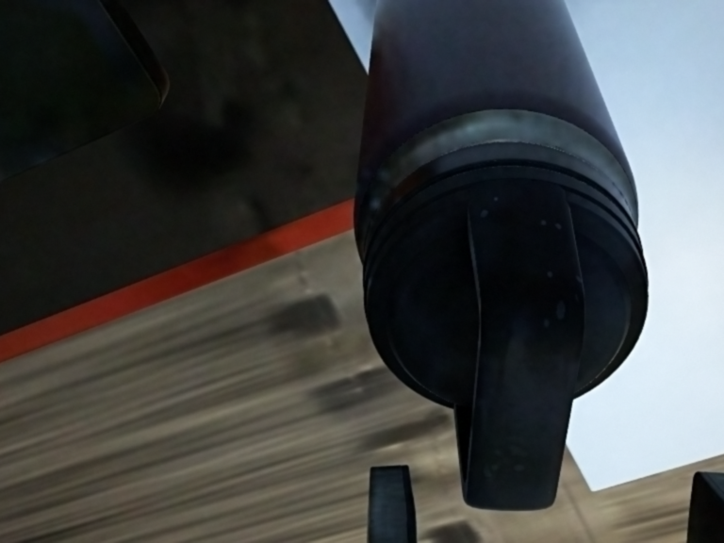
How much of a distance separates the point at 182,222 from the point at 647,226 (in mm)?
976

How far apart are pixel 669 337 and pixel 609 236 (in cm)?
34.6

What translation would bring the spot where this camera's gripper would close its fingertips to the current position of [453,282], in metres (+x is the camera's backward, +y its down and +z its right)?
(-0.050, -0.042, -0.012)

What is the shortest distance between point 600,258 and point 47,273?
1340 millimetres

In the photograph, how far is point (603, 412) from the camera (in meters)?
0.574

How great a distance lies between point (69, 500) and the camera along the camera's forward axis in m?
1.756

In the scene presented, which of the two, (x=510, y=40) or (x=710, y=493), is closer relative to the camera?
(x=710, y=493)

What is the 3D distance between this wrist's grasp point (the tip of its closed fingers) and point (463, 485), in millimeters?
59

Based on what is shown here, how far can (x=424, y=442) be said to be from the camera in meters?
1.619

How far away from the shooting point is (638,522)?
1721mm

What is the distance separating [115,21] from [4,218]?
1.063m

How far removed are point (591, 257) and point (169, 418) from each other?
4.845ft

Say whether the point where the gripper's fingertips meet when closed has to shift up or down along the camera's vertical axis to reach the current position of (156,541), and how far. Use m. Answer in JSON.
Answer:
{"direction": "down", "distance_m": 0.499}

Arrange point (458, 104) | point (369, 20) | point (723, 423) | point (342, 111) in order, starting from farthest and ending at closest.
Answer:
point (342, 111), point (723, 423), point (369, 20), point (458, 104)

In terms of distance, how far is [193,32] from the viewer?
3.902ft

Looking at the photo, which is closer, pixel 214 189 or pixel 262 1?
pixel 262 1

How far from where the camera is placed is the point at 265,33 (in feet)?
3.887

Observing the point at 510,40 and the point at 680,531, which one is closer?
the point at 510,40

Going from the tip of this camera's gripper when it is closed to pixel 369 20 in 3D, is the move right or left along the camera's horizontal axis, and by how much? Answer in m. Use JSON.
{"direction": "left", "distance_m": 0.031}

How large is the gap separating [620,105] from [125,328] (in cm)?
118.1

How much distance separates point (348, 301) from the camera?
143.8 cm

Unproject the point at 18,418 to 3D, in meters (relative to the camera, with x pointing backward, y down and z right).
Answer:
(-1.630, 0.263, -0.616)

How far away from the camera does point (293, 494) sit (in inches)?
67.61

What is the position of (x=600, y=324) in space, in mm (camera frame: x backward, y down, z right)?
(-223, 13, 60)

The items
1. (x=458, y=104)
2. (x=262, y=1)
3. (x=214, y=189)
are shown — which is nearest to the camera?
(x=458, y=104)

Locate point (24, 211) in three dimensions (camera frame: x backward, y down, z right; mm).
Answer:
(-1369, -90, -508)

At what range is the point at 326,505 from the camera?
1732 mm
